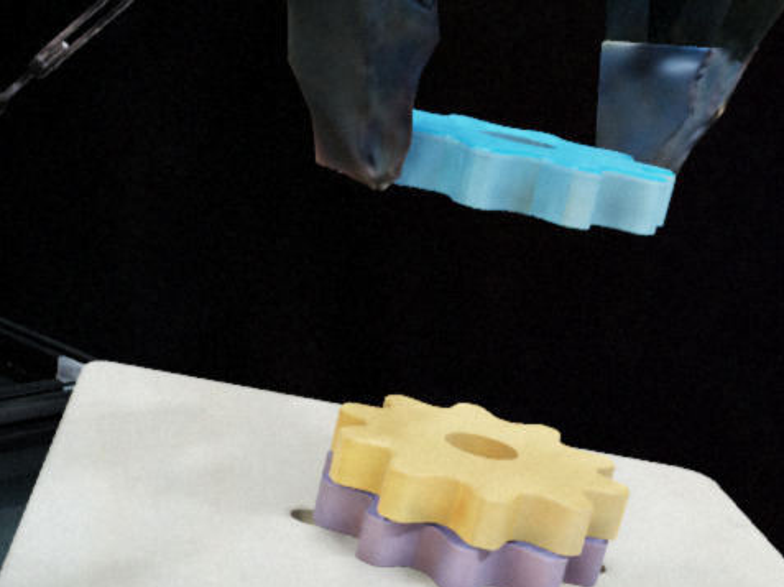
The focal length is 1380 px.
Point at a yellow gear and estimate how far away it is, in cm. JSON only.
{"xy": [485, 497], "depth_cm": 22.4}
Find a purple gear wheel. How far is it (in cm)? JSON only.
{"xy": [442, 559], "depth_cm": 23.0}
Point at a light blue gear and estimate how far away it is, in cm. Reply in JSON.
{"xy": [502, 180], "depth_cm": 20.8}
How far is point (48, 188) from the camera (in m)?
0.640
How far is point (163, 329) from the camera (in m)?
0.613
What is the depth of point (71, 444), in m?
0.258
